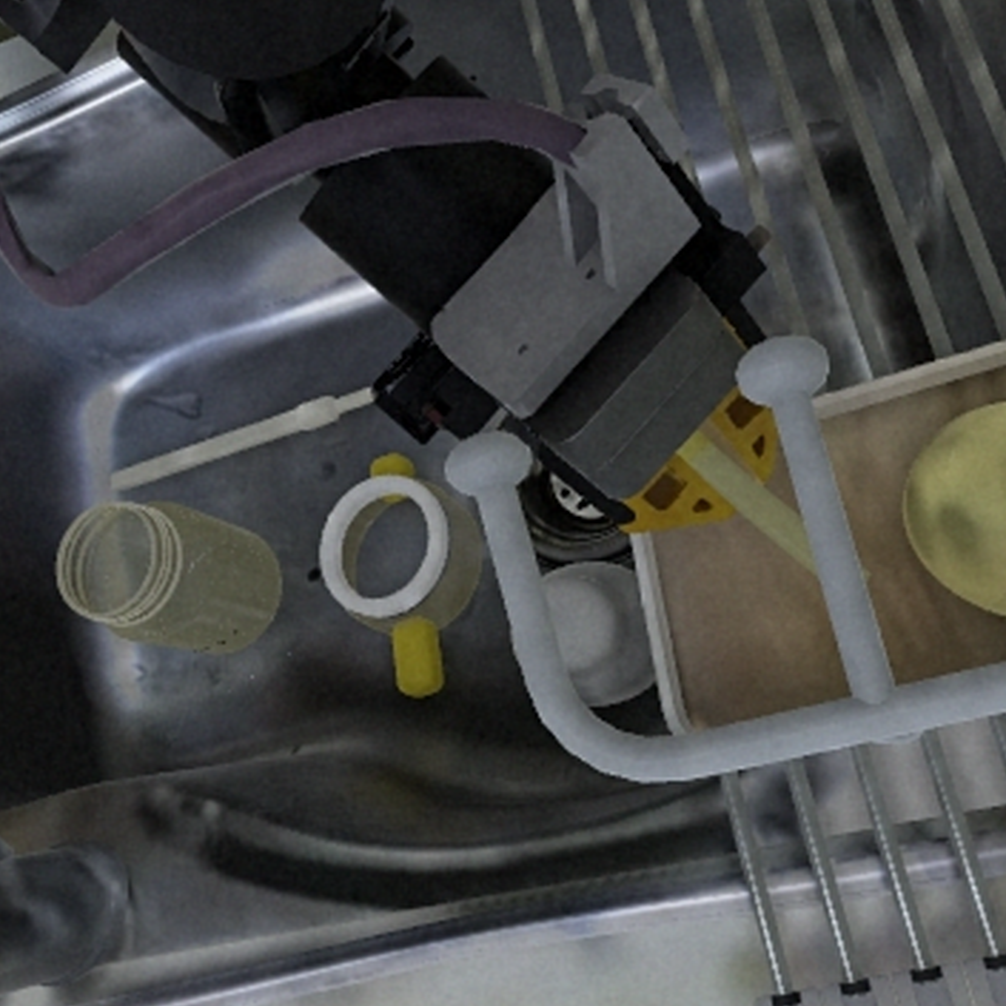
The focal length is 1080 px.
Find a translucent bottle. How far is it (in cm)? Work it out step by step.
Position in the image: (161, 571)
Edges: (59, 548), (278, 603)
Size in the image = sqrt((278 - 59)**2 + (603 - 548)**2) = 226 px
Real size ~ 12.1 cm
Depth = focal length * real size / size in the image = 1080 * 12.1 / 226 = 57.8 cm
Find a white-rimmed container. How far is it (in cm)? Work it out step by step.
Position in the image: (420, 679)
Edges: (352, 615), (475, 526)
Size in the image = sqrt((475 - 352)**2 + (615 - 526)**2) = 152 px
Real size ~ 8.1 cm
Depth = focal length * real size / size in the image = 1080 * 8.1 / 152 = 57.6 cm
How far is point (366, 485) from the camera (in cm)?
58.3
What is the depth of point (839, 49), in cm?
37.7
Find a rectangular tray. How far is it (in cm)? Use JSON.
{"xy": [733, 614], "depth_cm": 33.1}
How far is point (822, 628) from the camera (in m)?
0.322
